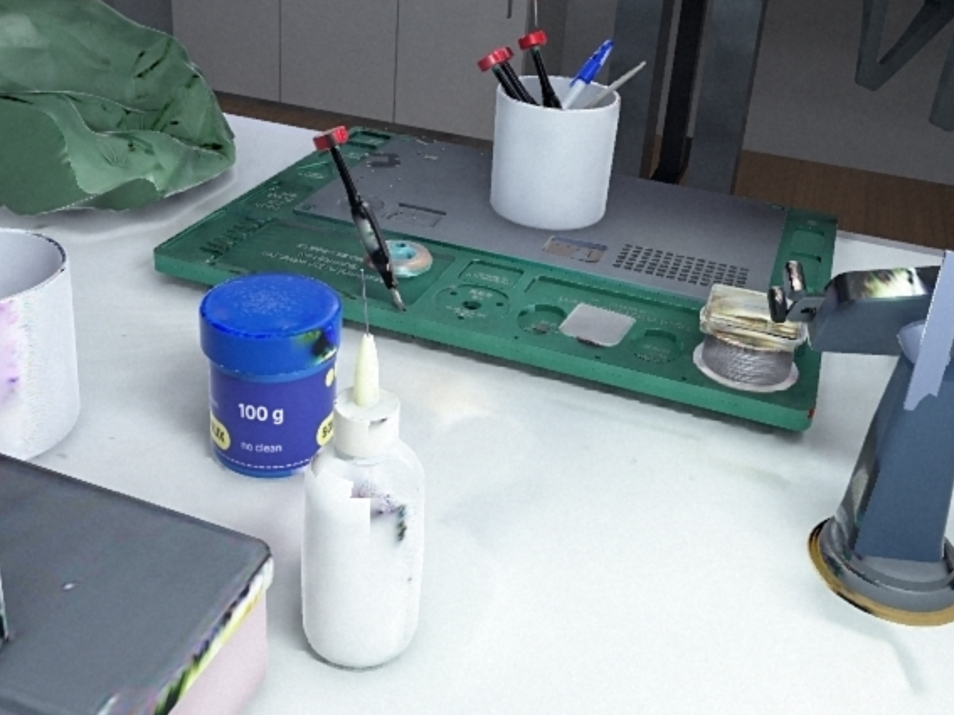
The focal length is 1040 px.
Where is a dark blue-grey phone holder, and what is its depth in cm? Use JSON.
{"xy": [901, 554], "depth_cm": 43.6}
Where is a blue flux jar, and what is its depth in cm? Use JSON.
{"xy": [268, 431], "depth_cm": 47.1}
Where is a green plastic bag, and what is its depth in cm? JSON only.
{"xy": [137, 110], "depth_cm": 77.9}
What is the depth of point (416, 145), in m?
0.850
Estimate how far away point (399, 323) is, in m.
0.595
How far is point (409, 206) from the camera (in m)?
0.734
